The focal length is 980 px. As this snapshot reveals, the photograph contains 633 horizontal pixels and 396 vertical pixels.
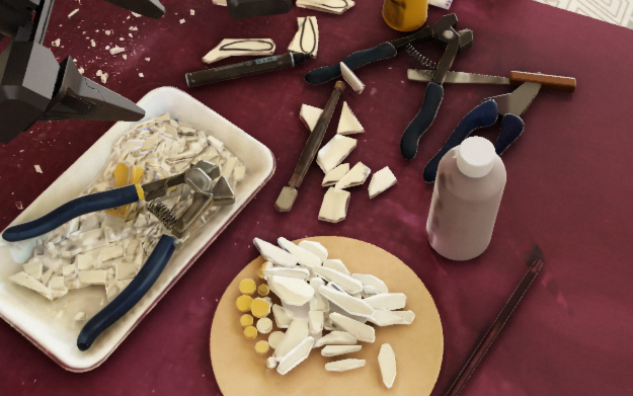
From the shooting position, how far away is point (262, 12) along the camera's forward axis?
3.119ft

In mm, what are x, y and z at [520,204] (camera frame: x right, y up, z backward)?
(199, -6, -952)

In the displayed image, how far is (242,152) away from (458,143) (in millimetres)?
214

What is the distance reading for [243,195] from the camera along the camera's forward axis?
0.936 metres

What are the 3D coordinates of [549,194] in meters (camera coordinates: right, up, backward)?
(0.229, 0.003, -0.958)

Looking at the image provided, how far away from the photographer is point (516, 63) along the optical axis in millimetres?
1042

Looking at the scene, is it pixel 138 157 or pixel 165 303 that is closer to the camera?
pixel 165 303

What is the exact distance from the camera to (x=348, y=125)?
99.4 cm

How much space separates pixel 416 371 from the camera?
0.859 m

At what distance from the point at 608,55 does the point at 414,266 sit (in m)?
0.335

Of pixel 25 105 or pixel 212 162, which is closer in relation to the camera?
pixel 25 105

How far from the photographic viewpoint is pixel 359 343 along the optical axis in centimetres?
87.3

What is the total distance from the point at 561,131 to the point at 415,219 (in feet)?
0.610

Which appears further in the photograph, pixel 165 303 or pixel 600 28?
pixel 600 28

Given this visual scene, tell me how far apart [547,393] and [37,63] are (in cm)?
51.4

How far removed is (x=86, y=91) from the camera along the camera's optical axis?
63.0 centimetres

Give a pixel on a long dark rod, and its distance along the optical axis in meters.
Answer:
(501, 319), 0.878 meters

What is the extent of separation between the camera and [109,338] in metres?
0.867

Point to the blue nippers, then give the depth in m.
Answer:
(165, 245), 0.893 m
